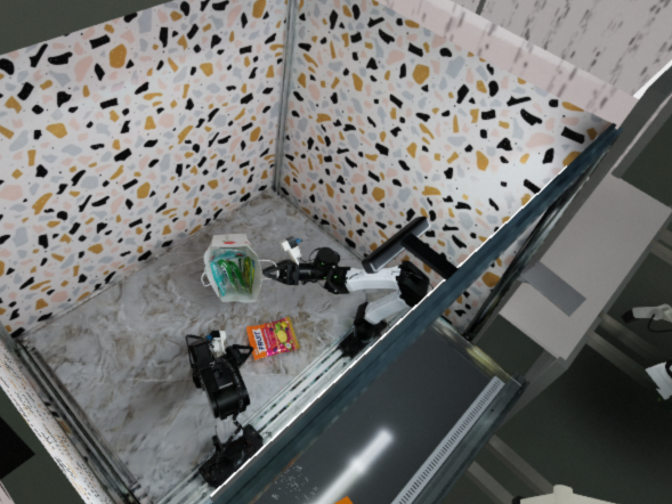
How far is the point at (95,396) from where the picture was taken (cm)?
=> That's 158 centimeters.
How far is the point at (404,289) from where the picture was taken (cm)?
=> That's 153 centimeters.
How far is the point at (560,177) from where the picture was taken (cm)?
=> That's 109 centimeters.
